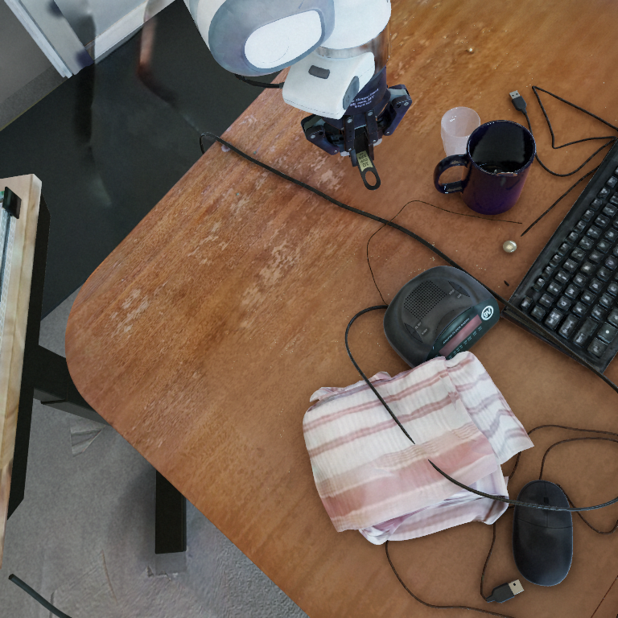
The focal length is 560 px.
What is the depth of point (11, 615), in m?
1.454
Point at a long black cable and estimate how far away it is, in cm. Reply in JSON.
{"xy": [530, 321], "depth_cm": 68.1}
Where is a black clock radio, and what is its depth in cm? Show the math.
Pixel: (438, 319)
Edge pixels: (399, 355), (474, 279)
Apparent size = sqrt((474 - 399)^2 + (355 - 279)^2) = 107 px
True size ≈ 13.2 cm
Depth = focal length * true size / apparent size = 560 * 13.2 / 107 = 69.1 cm
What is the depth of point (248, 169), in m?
0.859
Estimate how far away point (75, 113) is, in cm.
200.2
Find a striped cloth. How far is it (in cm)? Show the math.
Pixel: (441, 426)
Edge pixels: (313, 479), (522, 425)
Apparent size = sqrt((522 - 313)^2 + (479 - 425)^2) = 216 px
True size ≈ 23.9 cm
Depth = focal length * true size / apparent size = 560 * 23.9 / 216 = 62.0 cm
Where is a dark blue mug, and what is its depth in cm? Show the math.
Pixel: (482, 145)
Edge pixels: (465, 204), (510, 120)
Apparent size = sqrt((510 - 465)^2 + (204 - 120)^2) = 95 px
True size ≈ 11.9 cm
Depth = focal length * true size / apparent size = 560 * 11.9 / 95 = 70.1 cm
